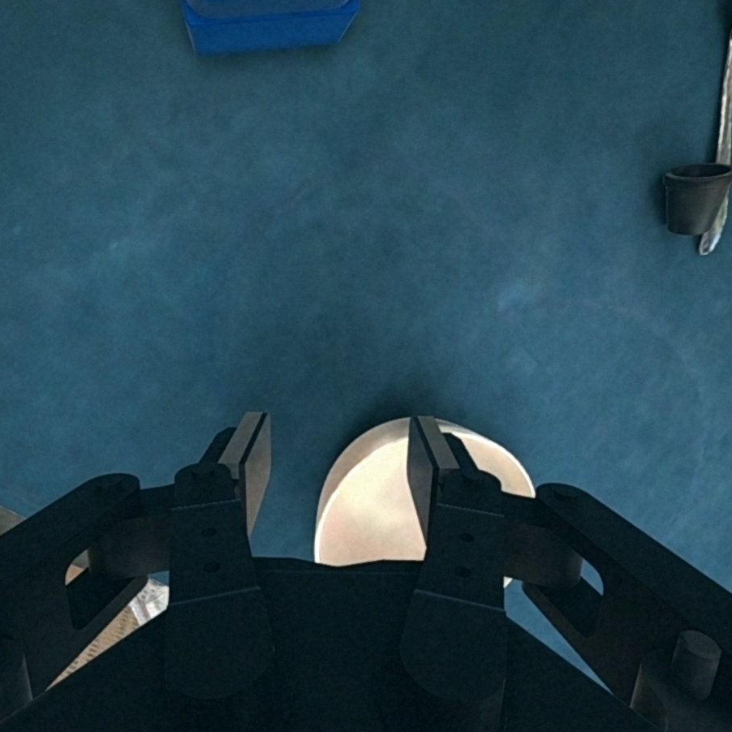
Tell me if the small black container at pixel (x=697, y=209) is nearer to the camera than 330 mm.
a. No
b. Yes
b.
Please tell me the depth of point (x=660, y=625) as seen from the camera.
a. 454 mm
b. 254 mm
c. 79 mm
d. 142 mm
c.
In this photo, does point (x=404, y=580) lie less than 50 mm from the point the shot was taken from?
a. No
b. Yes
a.
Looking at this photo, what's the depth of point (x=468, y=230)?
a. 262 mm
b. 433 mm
a.
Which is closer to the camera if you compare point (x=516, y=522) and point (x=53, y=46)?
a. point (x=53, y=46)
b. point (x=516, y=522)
b.
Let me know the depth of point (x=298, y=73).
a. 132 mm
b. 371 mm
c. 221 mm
c.
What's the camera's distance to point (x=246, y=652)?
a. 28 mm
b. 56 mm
b.
